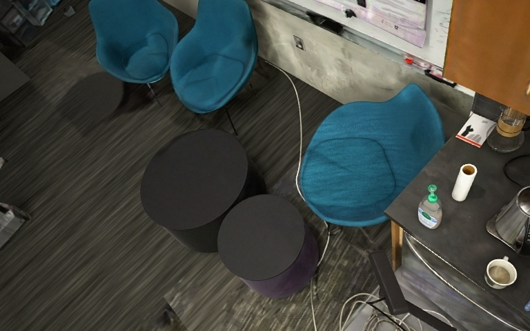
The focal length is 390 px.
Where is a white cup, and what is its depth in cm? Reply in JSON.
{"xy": [504, 270], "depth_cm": 132.4}
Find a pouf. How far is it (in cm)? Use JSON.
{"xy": [214, 174], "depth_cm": 246.8}
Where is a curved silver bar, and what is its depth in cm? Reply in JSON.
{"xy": [424, 262], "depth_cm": 151.8}
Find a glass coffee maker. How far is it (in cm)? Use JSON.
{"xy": [513, 136], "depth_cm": 149.0}
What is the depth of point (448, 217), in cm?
149.9
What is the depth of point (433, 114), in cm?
182.3
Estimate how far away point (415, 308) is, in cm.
111.7
